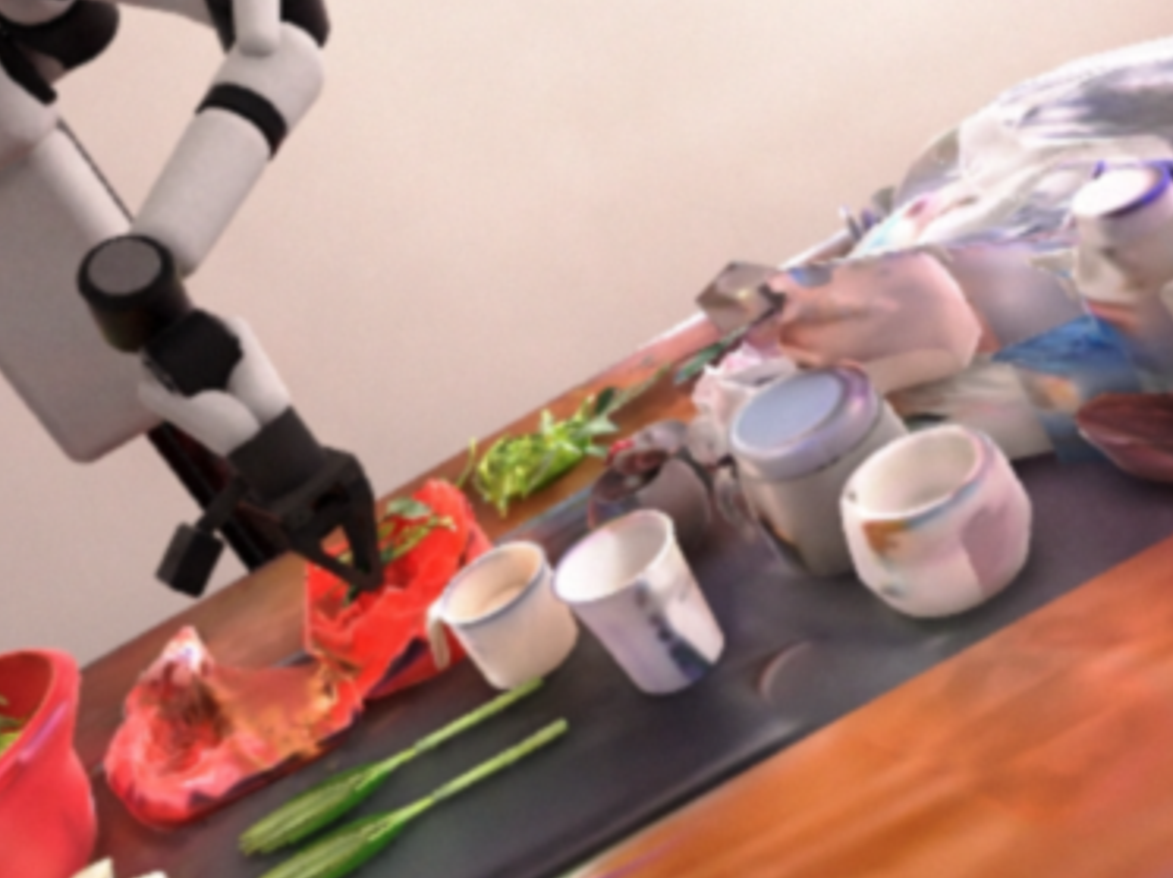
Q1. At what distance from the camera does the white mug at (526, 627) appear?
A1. I'd say 89.3 cm.

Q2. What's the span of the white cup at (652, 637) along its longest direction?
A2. 10.6 cm, roughly.

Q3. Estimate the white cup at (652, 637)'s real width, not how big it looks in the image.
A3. Best guess: 6.7 cm.

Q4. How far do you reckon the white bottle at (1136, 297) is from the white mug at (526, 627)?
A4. approx 41.1 cm

